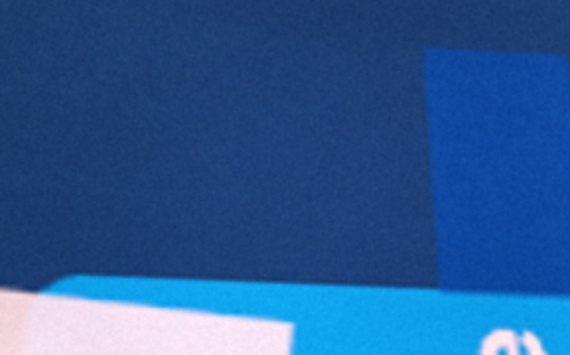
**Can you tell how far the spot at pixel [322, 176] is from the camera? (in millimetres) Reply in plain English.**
In camera coordinates, the spot at pixel [322, 176] has a depth of 77 mm.

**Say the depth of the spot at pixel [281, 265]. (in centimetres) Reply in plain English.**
Measured from the camera, the spot at pixel [281, 265] is 7.3 cm away.

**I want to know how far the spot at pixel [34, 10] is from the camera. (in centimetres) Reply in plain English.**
Looking through the camera, the spot at pixel [34, 10] is about 8.2 cm away.

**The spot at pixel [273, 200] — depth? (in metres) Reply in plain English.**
The estimated depth of the spot at pixel [273, 200] from the camera is 0.075 m.

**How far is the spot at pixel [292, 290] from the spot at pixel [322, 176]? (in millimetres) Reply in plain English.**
The real-world distance between the spot at pixel [292, 290] and the spot at pixel [322, 176] is approximately 9 mm.

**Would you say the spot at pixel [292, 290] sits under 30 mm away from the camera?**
no

